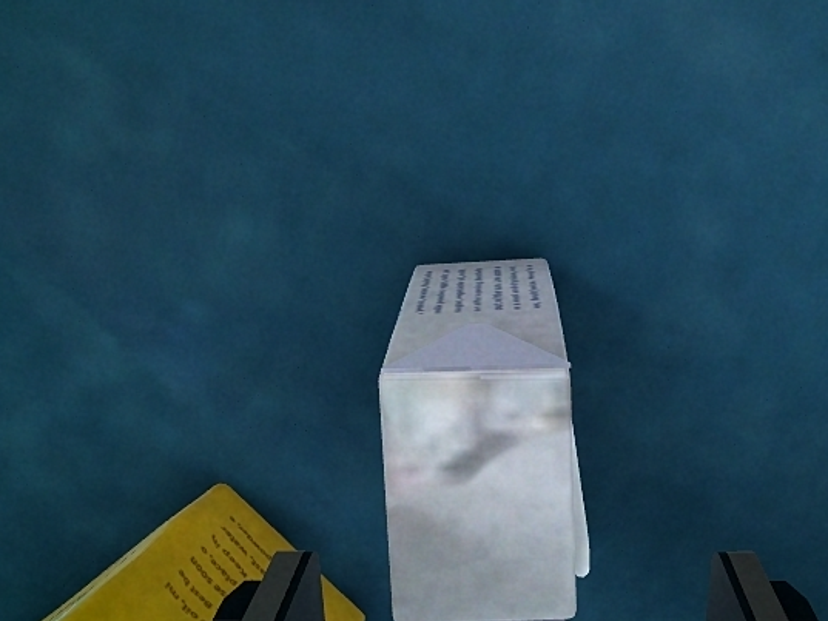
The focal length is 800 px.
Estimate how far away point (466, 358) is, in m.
0.17
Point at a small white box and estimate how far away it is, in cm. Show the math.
Position in the image: (514, 520)
Edge pixels: (382, 452), (575, 441)
Size in pixels = √((575 − 382)² + (452 − 441)²) = 193 px
True size ≈ 4.1 cm
Distance from the camera = focal length × true size / size in pixels = 800 × 4.1 / 193 = 17.0 cm
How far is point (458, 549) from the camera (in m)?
0.18
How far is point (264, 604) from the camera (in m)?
0.13
